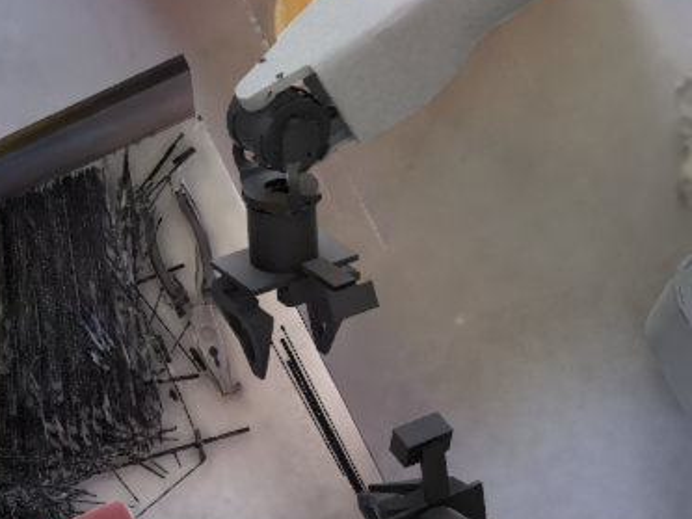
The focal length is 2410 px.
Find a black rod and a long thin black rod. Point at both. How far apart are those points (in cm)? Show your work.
Black rod: at (359, 488), depth ≈ 199.9 cm
Long thin black rod: at (17, 252), depth ≈ 212.2 cm
Offset in the image plane ≈ 35.4 cm
Depth offset = 212.2 - 199.9 = 12.3 cm
Total distance = sqrt(offset in the image plane^2 + depth offset^2) = sqrt(35.4^2 + 12.3^2) = 37.5 cm
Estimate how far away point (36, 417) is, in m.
2.084
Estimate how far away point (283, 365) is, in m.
2.030
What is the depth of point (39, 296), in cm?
211.0
